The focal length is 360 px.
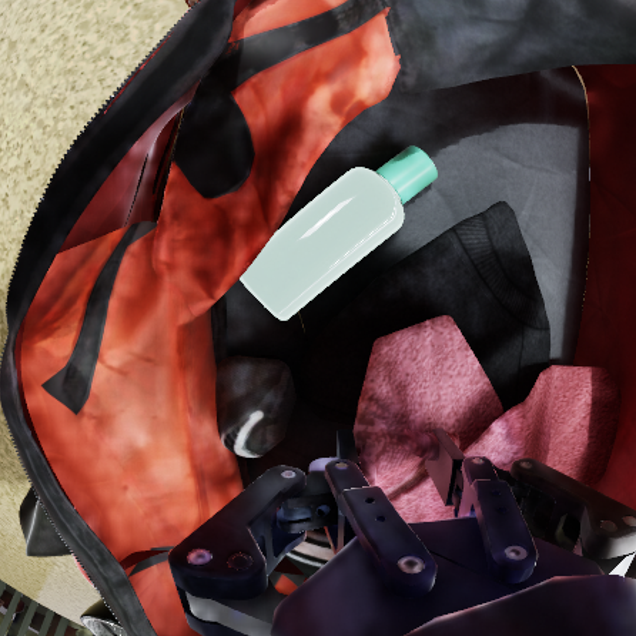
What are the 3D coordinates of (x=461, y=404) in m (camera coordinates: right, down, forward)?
(0.071, 0.041, 0.163)

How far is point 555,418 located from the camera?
0.600ft

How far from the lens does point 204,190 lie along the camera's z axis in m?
0.138

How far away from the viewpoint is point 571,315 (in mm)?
221

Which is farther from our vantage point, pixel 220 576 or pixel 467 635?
pixel 220 576

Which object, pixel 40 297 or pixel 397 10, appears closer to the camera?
pixel 397 10

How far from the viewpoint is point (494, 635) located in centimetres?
2.5

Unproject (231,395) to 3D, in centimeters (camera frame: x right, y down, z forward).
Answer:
(-4.9, 4.3, 19.5)

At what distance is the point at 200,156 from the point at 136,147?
0.026m

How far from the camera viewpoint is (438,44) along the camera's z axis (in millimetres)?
86

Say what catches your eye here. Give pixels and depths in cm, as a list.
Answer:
- green bottle (378,211): 16.9 cm

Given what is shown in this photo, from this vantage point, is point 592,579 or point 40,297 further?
point 40,297

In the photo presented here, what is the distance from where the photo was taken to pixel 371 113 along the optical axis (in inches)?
6.94

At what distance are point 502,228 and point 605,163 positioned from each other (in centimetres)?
11.3

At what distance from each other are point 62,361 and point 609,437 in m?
0.328

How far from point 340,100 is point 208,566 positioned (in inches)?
5.26

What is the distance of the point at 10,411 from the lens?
0.303 ft

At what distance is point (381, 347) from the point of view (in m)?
0.157
